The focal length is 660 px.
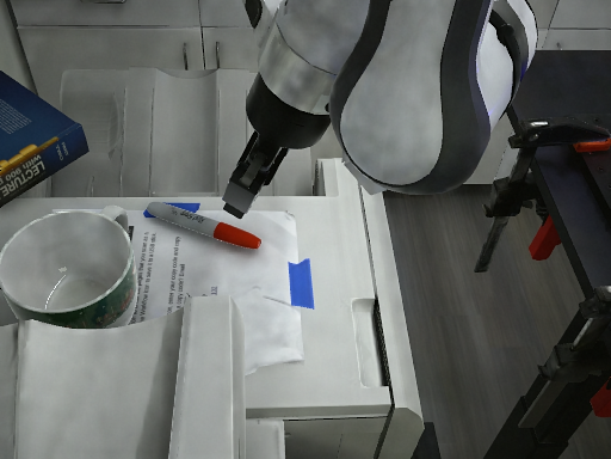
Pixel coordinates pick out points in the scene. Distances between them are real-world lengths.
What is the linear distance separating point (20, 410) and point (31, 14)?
142.7cm

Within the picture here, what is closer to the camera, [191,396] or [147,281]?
[191,396]

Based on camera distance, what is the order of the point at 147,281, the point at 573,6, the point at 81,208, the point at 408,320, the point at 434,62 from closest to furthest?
the point at 434,62 → the point at 147,281 → the point at 81,208 → the point at 573,6 → the point at 408,320

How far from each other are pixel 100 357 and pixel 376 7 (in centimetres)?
28.8

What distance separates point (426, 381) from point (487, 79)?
1.47 m

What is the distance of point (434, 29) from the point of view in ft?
1.13

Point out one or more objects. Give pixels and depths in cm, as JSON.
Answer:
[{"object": "marker", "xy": [201, 220], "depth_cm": 74.2}]

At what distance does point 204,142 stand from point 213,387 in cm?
57.9

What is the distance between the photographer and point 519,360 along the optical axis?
180.6cm

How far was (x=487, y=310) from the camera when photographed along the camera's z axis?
75.20 inches

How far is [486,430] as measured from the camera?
5.478 ft

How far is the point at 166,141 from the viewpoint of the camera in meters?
0.92

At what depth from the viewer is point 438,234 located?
209.0 centimetres

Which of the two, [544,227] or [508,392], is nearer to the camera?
[544,227]

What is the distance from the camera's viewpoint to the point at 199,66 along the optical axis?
5.701ft

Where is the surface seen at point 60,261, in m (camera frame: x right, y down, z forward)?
(-0.251, 0.032, 0.679)

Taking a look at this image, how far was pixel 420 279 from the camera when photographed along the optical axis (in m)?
1.97

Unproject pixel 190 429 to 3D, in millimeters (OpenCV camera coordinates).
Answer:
(-65, 113, 376)
